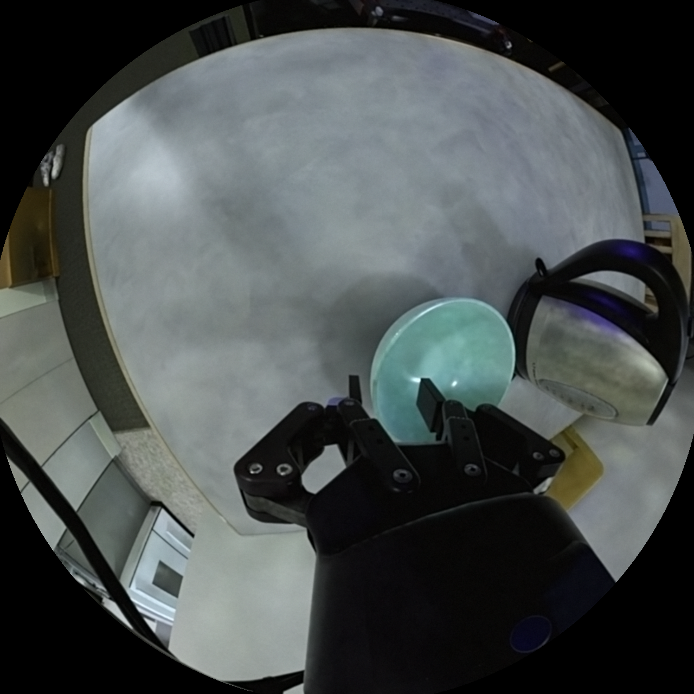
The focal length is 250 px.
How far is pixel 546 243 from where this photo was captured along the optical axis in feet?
0.81

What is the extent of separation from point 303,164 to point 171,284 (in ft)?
0.60

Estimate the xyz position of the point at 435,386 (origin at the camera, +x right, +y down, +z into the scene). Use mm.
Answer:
(57, 26, 151)

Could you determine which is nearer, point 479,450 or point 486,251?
point 479,450

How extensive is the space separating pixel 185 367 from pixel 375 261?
0.775 ft

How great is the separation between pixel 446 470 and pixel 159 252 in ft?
0.98

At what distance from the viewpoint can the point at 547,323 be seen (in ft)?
0.66

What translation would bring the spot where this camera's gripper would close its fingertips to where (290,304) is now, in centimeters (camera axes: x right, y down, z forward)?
(-8.4, -7.0, 6.3)

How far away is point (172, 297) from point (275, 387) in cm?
15.0

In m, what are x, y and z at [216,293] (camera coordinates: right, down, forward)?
(-0.131, -0.054, 0.218)

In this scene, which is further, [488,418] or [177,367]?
[177,367]

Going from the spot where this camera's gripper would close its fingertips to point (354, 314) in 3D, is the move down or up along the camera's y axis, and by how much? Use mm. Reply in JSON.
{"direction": "up", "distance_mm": 62}

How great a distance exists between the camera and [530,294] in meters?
0.24

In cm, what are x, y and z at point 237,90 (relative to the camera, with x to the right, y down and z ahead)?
(-12.0, -28.2, 14.4)

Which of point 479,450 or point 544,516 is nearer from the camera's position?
point 544,516

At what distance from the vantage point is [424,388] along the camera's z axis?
0.16m

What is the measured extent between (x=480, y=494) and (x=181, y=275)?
0.28 m

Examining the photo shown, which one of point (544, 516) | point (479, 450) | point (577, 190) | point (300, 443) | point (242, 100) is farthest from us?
point (577, 190)

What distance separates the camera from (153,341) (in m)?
0.22

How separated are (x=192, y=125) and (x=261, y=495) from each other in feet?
1.09

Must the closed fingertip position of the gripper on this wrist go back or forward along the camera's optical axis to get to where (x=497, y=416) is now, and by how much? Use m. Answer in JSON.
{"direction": "back", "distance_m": 0.062}

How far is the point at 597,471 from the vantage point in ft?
0.95

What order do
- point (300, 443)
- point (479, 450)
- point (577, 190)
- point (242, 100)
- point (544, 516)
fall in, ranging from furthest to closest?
point (577, 190), point (242, 100), point (300, 443), point (479, 450), point (544, 516)

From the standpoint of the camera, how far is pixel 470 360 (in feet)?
0.84

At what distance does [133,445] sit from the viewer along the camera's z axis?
1.08 m

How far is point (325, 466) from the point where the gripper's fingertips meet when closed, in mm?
194

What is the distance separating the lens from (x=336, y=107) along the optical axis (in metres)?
0.17
